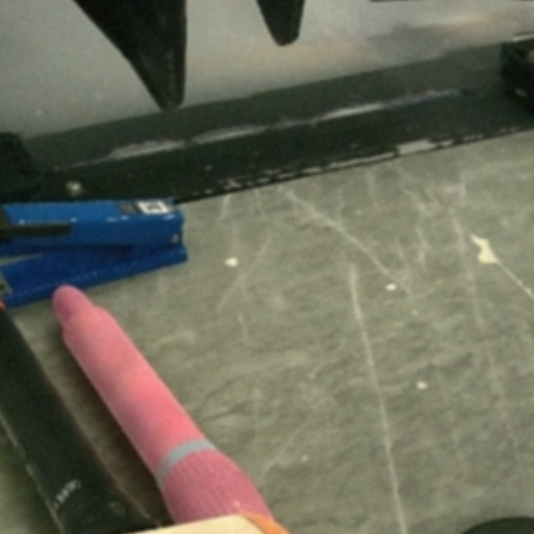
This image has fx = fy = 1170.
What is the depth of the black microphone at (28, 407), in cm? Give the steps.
Actual size ≈ 3.5 cm
Edge pixels: (2, 422), (59, 391)
Size in the image = √((59 − 2)² + (422 − 391)²) = 65 px
Depth = focal length × actual size ÷ size in the image = 1170 × 3.5 ÷ 65 = 63.0 cm
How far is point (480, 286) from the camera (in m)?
0.78
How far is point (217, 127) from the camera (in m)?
0.90
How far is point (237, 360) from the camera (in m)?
0.72
